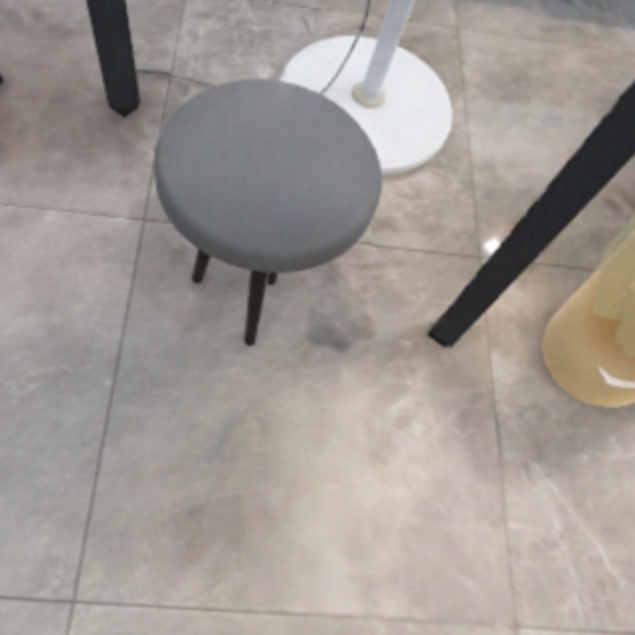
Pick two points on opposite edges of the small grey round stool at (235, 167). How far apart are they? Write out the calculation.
Real size ≈ 26.9 cm
Opposite edges: (177, 108), (329, 261)
Apparent size = √((329 - 177)² + (261 - 108)²) = 216 px
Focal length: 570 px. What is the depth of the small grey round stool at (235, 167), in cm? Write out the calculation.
Depth = focal length × real size / apparent size = 570 × 26.9 / 216 = 71.0 cm
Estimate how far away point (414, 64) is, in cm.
118.3
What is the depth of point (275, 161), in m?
0.686
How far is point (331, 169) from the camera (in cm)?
69.2
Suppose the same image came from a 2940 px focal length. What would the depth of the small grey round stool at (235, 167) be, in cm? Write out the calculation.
Depth = focal length × real size / apparent size = 2940 × 26.9 / 216 = 366.1 cm
